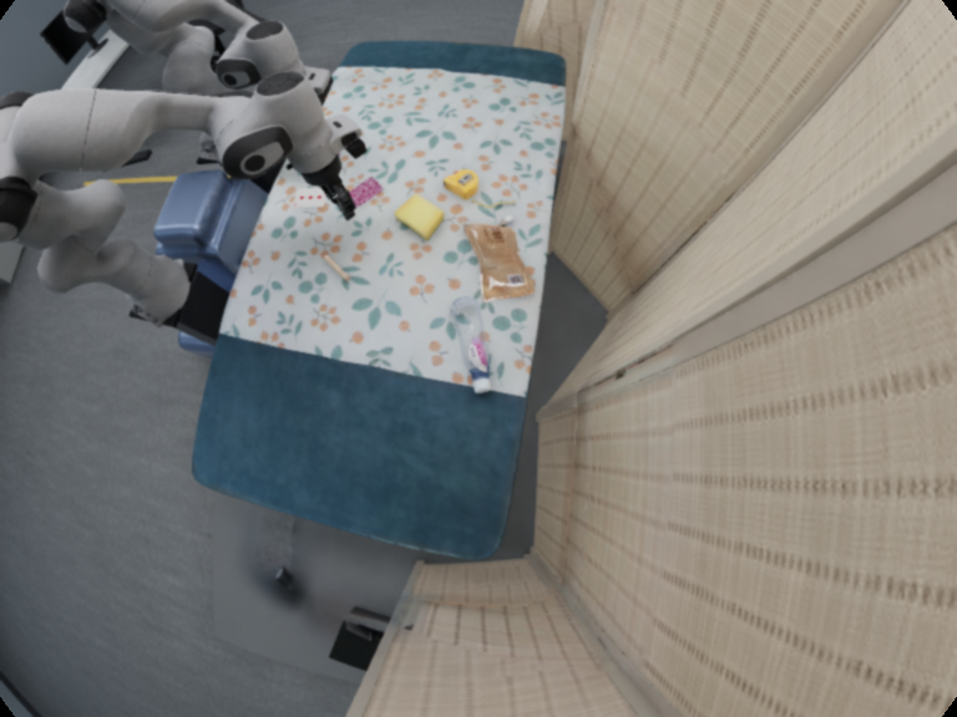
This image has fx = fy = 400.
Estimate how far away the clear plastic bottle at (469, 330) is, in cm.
76.2
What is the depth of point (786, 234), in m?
0.304
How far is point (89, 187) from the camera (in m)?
0.456
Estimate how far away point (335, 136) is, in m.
0.564
